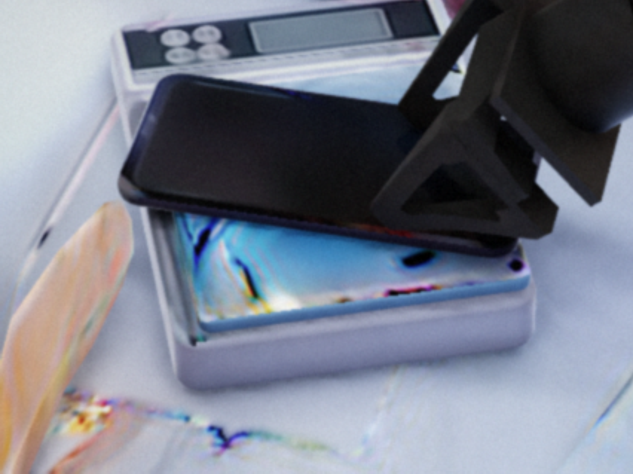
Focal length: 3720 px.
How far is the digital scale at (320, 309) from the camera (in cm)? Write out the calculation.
Actual span ≈ 15.9 cm
Edges: (159, 297), (533, 331)
Span in the image = √((533 − 159)² + (331 − 297)²) = 376 px
Depth = focal length × actual span / span in the image = 3720 × 15.9 / 376 = 157.3 cm
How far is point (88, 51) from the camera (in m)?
1.724
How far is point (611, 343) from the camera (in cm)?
159.3
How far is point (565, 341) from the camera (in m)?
1.594
